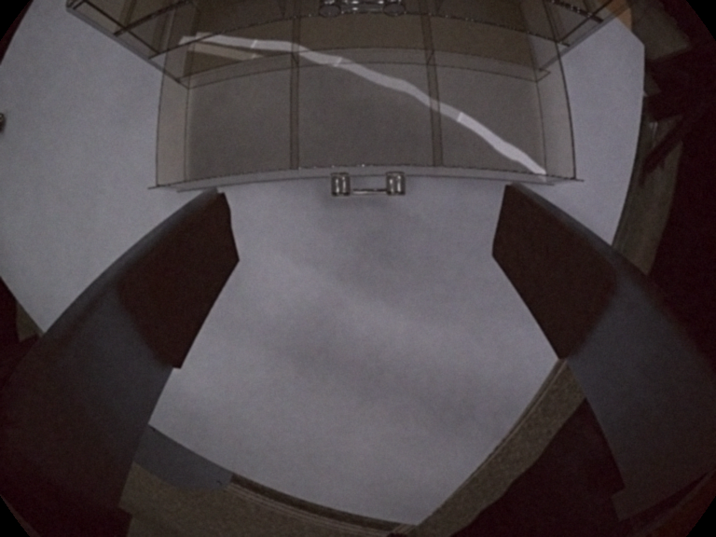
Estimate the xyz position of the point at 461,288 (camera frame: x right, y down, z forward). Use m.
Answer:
(0.057, 0.011, 0.155)

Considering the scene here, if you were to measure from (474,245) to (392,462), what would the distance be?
0.160 m

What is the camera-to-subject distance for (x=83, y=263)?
6.15 inches

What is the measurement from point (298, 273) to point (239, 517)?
60.53 inches

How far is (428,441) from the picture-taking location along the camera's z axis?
0.571 ft

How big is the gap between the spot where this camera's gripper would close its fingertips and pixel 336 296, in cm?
7.7

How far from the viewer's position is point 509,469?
87.6 cm

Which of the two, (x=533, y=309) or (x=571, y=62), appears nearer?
(x=533, y=309)

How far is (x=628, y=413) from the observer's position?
3.1 centimetres

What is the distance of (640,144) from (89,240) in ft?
4.446

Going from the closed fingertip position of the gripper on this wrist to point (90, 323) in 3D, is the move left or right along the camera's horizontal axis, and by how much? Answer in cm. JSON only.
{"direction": "left", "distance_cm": 4.5}

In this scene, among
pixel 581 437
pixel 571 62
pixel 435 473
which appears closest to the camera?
pixel 571 62

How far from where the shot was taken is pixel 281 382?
167 millimetres

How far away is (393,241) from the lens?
151 millimetres

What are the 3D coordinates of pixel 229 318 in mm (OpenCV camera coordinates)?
(-76, 30, 160)

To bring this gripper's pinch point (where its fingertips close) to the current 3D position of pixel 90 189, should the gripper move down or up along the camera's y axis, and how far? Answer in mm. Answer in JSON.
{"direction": "up", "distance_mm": 44}

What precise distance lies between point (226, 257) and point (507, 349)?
0.539ft

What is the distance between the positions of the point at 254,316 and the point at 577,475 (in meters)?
1.186

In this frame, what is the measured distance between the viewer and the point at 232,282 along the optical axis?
0.156 m

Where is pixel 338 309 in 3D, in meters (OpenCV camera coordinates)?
(-0.010, 0.023, 0.158)

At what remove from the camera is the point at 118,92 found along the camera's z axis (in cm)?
13.4

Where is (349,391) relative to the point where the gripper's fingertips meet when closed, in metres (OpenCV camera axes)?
(-0.008, 0.089, 0.080)

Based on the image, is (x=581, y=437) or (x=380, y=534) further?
(x=380, y=534)

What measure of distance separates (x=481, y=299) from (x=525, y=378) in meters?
0.071

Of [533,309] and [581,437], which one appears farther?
[581,437]

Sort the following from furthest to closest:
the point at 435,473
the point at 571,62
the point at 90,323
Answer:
1. the point at 435,473
2. the point at 571,62
3. the point at 90,323

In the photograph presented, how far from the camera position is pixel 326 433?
0.173 m
